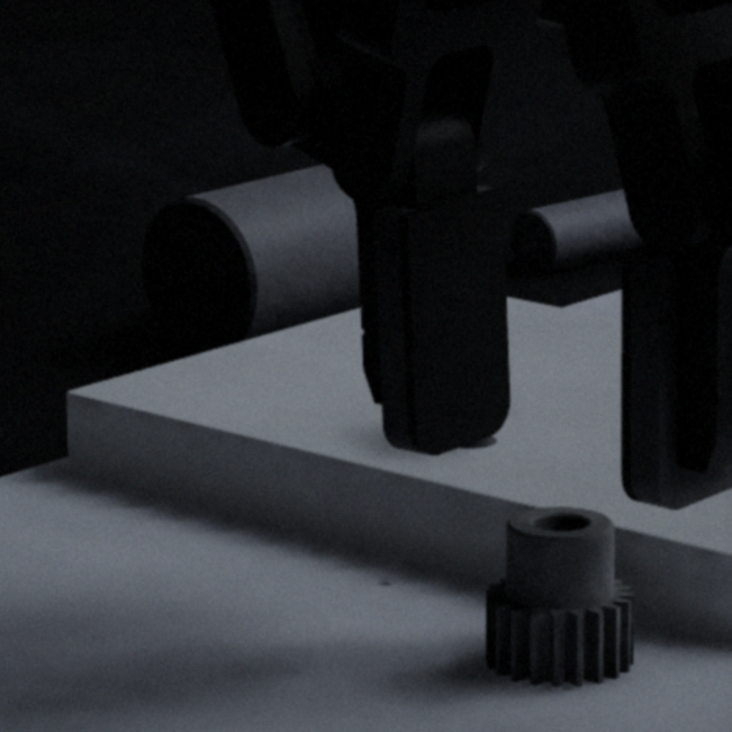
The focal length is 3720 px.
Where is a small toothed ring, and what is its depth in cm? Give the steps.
Location: (560, 563)
Endpoints: (559, 506), (559, 686)
Apparent size = 686 − 506 = 180 px
Real size ≈ 2.8 cm
Distance from the camera = focal length × real size / apparent size = 3720 × 2.8 / 180 = 57.9 cm
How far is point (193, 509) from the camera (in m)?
0.635
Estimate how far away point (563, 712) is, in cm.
53.7
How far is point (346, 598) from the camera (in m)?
0.588
